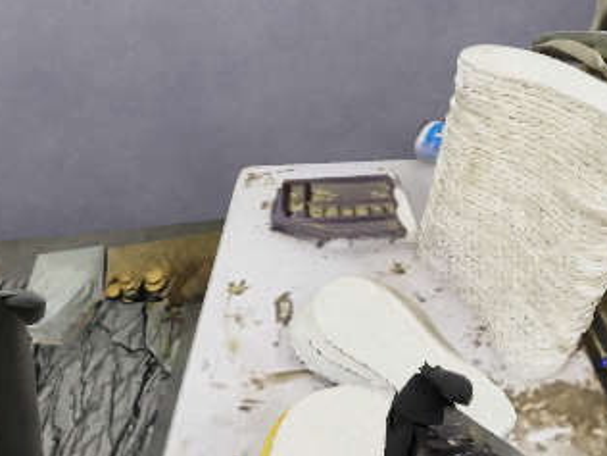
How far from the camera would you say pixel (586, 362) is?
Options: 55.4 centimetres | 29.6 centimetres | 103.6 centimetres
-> 29.6 centimetres
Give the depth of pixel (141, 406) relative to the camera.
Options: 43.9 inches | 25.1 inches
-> 43.9 inches
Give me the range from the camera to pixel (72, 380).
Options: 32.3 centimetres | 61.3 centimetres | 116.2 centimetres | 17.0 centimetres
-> 116.2 centimetres
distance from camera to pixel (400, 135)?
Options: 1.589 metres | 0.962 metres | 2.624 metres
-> 1.589 metres
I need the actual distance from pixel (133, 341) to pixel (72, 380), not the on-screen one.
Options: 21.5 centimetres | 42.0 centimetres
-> 21.5 centimetres
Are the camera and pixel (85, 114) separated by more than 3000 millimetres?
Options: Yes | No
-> No
